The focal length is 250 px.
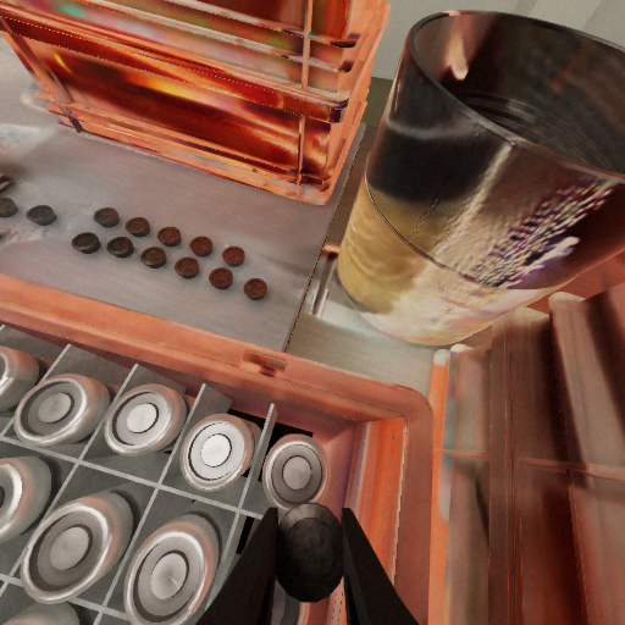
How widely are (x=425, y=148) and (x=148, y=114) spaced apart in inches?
13.55

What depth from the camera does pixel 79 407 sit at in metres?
0.119

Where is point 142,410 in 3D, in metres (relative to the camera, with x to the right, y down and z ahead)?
(-0.084, 0.048, 0.122)

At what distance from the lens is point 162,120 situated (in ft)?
0.985

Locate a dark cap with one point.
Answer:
(316, 531)

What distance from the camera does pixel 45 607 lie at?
0.317 feet

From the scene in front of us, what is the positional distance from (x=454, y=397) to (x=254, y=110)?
13.38 inches

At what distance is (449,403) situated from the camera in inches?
8.12

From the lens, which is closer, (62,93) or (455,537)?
(455,537)

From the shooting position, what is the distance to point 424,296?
18.7 centimetres

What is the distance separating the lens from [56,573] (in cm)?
9.7

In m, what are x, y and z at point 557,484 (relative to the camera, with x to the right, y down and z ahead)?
(0.113, 0.079, 0.115)

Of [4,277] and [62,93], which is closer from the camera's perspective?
[4,277]

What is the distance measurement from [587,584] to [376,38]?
1.556 feet

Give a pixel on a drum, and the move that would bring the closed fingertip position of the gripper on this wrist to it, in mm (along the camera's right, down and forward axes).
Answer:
[425, 248], offset (73, -112, 73)

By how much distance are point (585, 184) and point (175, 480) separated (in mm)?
229

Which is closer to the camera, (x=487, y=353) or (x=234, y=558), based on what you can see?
(x=234, y=558)

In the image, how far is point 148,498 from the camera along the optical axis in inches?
5.19

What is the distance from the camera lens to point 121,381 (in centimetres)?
19.0
